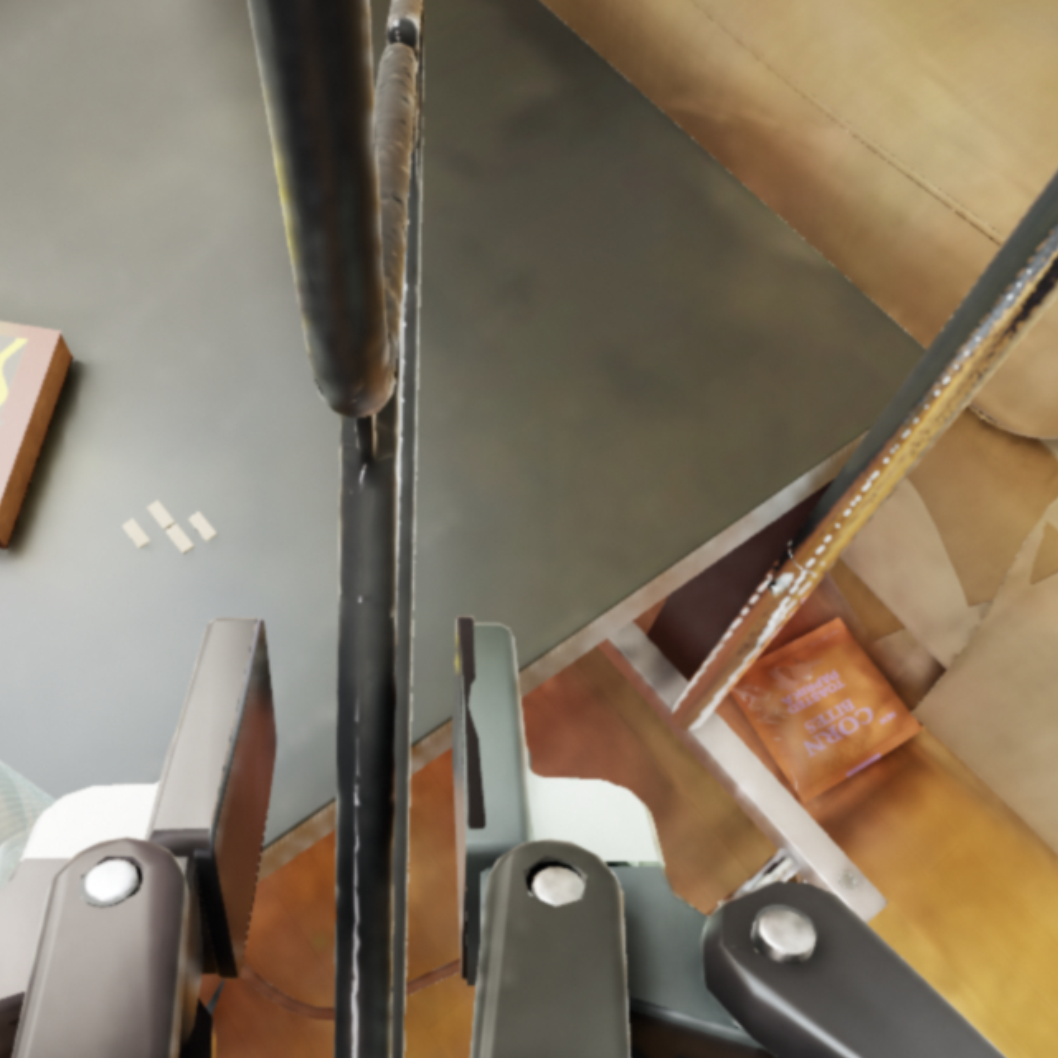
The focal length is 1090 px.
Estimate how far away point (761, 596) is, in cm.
58.4
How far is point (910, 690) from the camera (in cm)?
91.9
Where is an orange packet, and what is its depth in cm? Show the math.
Position in the image: (850, 723)
Edges: (784, 645), (864, 767)
Apparent span = sqrt((864 - 784)^2 + (767 - 645)^2) = 146 px
Real span: about 11.6 cm
Distance from the camera = focal length * real span / apparent span = 1090 * 11.6 / 146 = 86.6 cm
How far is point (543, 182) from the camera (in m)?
0.56
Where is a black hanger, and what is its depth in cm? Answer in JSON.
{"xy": [334, 202], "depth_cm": 7.1}
